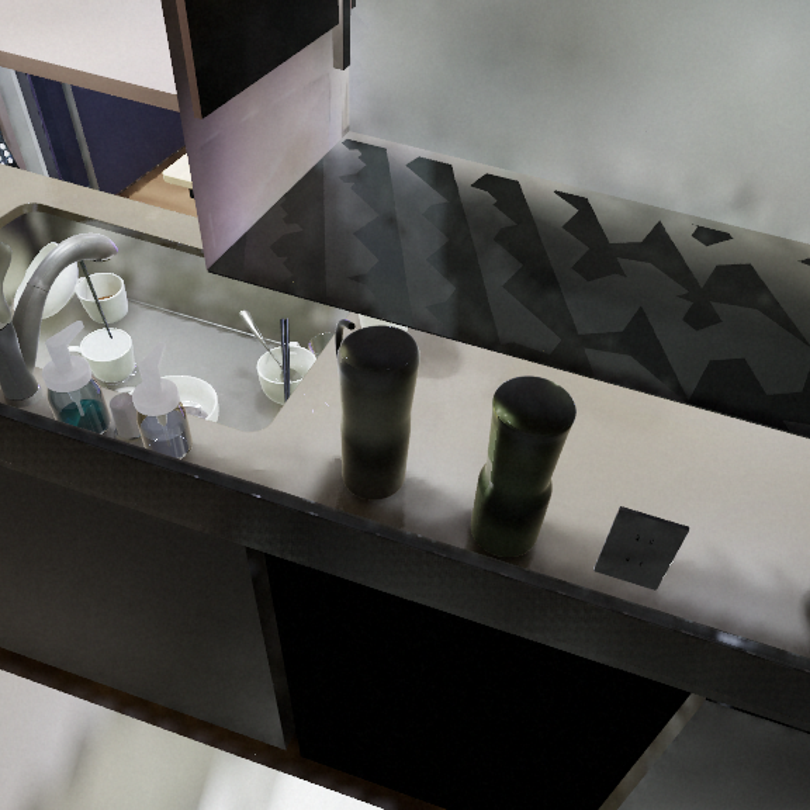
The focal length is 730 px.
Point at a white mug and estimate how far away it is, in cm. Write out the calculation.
Position in the image: (117, 370)
Opposite edges: (90, 333), (130, 376)
Span in pixels = √((130 − 90)² + (376 − 333)²) = 59 px
True span ≈ 10.7 cm
Distance from the camera = focal length × true span ÷ span in pixels = 730 × 10.7 ÷ 59 = 132.4 cm
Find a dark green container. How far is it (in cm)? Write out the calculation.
Position in the image: (509, 474)
Opposite edges: (486, 456), (551, 476)
Span in pixels = √((551 − 486)² + (476 − 456)²) = 68 px
True span ≈ 8.5 cm
Distance from the camera = focal length × true span ÷ span in pixels = 730 × 8.5 ÷ 68 = 91.2 cm
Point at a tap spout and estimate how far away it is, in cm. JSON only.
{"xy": [27, 332], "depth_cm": 105.0}
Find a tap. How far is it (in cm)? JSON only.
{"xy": [21, 386], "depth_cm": 106.7}
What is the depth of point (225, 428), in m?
1.11
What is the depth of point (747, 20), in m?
0.70
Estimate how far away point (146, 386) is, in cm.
96.4
